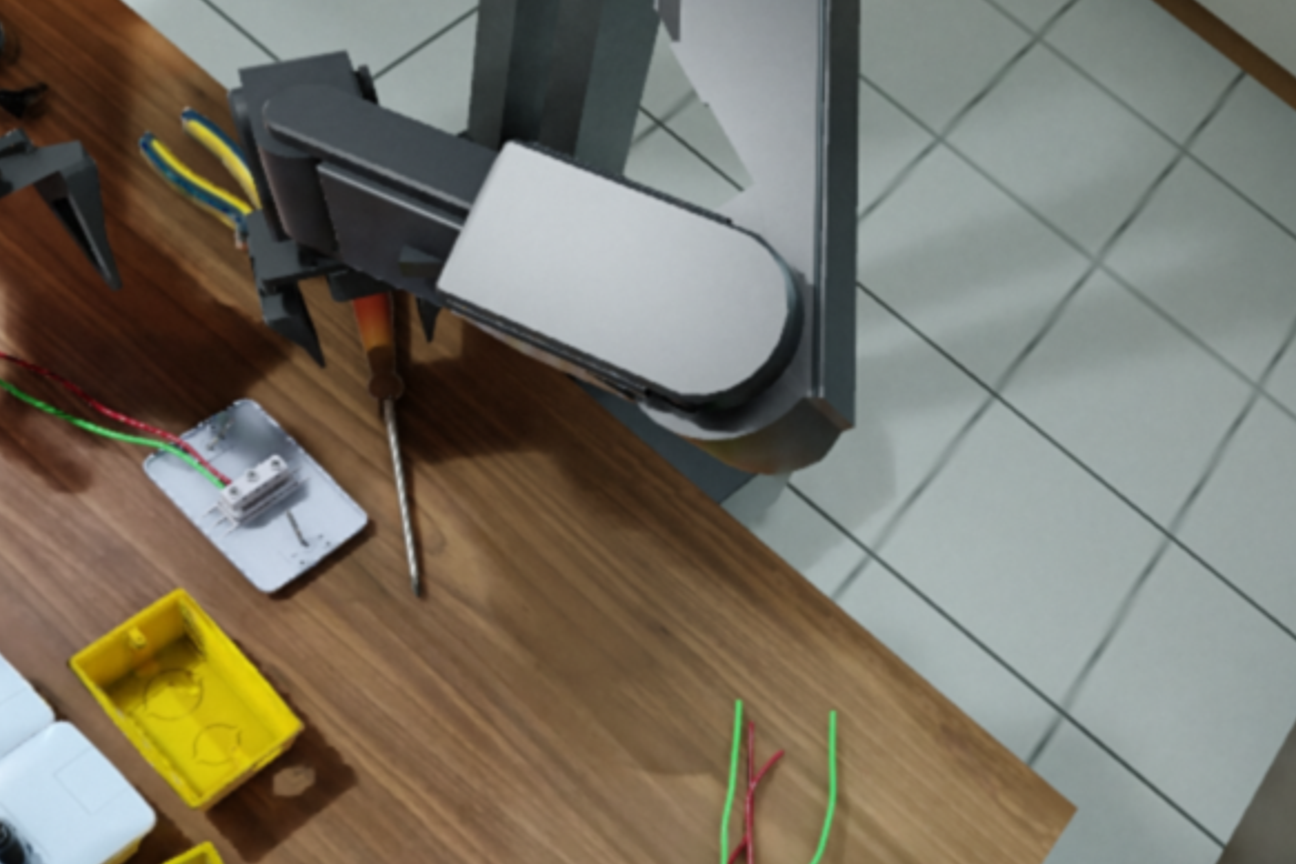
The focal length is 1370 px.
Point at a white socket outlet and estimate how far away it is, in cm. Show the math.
Pixel: (274, 543)
Opposite edges: (191, 430), (319, 559)
Size in pixels = √((319 - 191)² + (559 - 430)²) = 182 px
Actual size ≈ 12.1 cm
Depth = focal length × actual size / size in pixels = 1370 × 12.1 / 182 = 91.1 cm
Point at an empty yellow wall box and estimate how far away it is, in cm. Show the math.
Pixel: (165, 707)
Opposite edges: (121, 624), (254, 775)
Size in pixels = √((254 - 121)² + (775 - 624)²) = 201 px
Actual size ≈ 11.6 cm
Depth = focal length × actual size / size in pixels = 1370 × 11.6 / 201 = 79.1 cm
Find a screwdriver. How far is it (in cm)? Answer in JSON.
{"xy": [381, 332], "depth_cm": 93.9}
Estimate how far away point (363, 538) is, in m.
0.890
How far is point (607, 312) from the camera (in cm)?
59.1
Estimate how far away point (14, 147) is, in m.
0.749
